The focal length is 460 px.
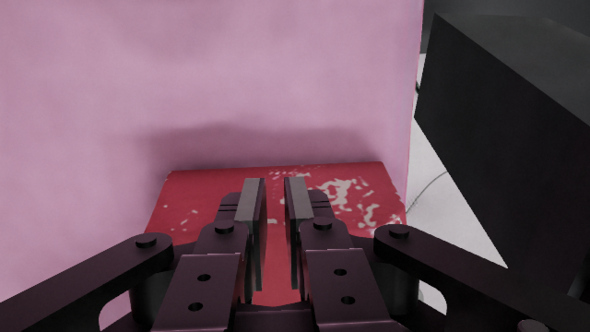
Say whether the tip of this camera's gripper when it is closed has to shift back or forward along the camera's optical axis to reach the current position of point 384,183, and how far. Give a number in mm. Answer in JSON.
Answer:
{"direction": "forward", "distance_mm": 67}

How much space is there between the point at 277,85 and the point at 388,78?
0.053 m

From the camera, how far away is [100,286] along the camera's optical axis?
93mm

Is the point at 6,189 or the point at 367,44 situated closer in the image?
the point at 367,44

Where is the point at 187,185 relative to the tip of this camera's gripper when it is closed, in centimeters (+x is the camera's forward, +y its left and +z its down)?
(7.0, 4.6, -0.6)

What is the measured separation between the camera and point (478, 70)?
43.9 cm

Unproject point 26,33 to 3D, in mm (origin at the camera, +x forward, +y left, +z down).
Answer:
(203, 118, -58)

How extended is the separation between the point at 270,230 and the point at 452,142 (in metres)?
0.355

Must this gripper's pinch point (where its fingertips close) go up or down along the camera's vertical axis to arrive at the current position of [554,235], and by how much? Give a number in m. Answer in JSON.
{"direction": "down", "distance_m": 0.033}

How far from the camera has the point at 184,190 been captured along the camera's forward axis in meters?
0.222

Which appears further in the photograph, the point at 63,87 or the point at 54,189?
the point at 54,189

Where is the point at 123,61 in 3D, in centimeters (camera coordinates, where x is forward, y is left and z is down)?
(21.1, 7.8, -4.8)

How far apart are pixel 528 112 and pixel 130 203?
0.963 feet

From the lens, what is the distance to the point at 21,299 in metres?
0.090

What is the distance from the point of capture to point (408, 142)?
24.0 cm

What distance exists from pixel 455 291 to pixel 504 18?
543mm

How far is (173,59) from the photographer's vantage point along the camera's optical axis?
0.694ft

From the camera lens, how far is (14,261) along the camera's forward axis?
10.55 inches

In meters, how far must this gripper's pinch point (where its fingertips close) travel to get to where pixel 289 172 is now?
0.079

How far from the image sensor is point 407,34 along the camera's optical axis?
0.690 feet

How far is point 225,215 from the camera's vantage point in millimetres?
137

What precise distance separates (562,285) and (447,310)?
0.860 ft

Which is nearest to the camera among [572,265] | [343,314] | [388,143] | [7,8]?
[343,314]

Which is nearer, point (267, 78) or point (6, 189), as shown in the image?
point (267, 78)

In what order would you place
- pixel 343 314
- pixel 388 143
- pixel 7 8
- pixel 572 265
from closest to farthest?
pixel 343 314
pixel 7 8
pixel 388 143
pixel 572 265

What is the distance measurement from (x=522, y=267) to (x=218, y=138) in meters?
0.264

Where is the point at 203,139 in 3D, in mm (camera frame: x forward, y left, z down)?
(233, 46, -13)
